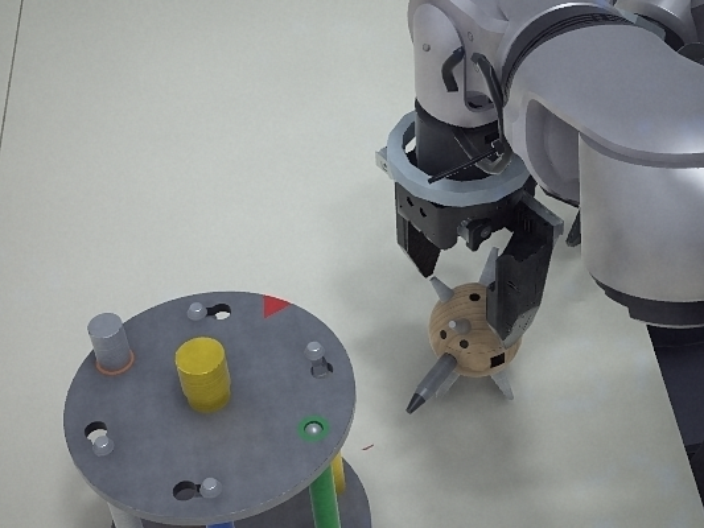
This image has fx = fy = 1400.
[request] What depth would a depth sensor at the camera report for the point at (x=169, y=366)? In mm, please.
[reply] 653 mm
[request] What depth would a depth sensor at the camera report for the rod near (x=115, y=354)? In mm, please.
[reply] 646 mm
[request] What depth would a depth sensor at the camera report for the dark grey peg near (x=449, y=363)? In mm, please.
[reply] 748 mm
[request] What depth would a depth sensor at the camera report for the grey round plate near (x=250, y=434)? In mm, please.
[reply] 621 mm
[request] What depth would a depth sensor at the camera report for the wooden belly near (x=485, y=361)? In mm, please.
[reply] 748 mm
